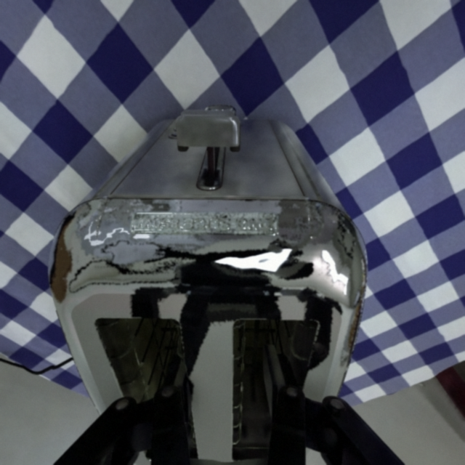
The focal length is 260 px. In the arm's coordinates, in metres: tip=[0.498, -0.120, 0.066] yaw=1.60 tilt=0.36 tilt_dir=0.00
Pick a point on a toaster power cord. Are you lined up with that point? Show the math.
Toaster power cord: pixel (32, 371)
Spot straight below the gripper: (232, 263)
Gap right in the picture: about -0.294 m
Gap up in the picture: about -0.210 m
Picture right, in the arm's axes = (cos(yaw), sin(yaw)) = (cos(1.60), sin(1.60)) = (-0.029, 1.000)
Picture up, in the arm's axes = (-sin(yaw), cos(yaw)) = (-1.000, -0.029)
Move = gap right * picture right + gap up * picture up = -0.294 * (-0.029, 1.000) + (-0.210) * (-1.000, -0.029) = (0.219, -0.288) m
Goal = tip + move = (0.498, -0.120) + (0.219, -0.288) = (0.717, -0.408) m
Length of the move = sqrt(0.219^2 + (-0.288)^2) = 0.362 m
Lined up (within 0.02 m)? 0.362 >= 0.02, so no
